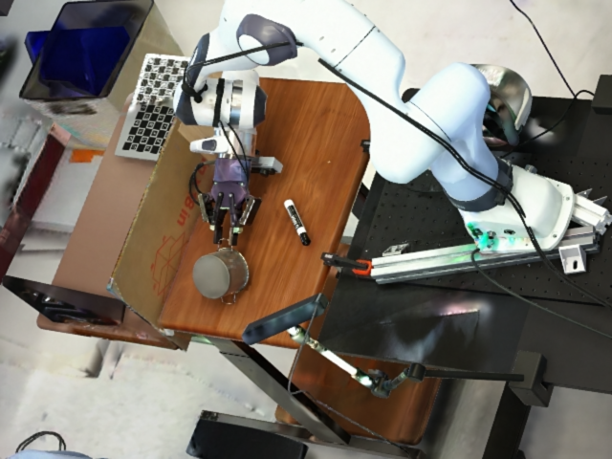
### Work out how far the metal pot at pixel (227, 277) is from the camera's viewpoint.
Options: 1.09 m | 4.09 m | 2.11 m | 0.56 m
4.09 m

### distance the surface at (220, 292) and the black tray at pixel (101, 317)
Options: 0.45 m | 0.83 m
0.45 m

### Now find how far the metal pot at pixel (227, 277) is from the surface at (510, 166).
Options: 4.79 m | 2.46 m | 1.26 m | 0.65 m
0.65 m

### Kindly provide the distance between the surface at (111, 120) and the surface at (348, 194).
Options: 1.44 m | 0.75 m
1.44 m

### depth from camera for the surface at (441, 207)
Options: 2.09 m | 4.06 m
4.06 m

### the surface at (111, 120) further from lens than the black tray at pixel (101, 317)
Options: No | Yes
Yes

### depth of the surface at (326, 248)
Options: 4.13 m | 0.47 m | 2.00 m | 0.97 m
4.13 m

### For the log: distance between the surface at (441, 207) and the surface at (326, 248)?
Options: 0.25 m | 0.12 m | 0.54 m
0.25 m

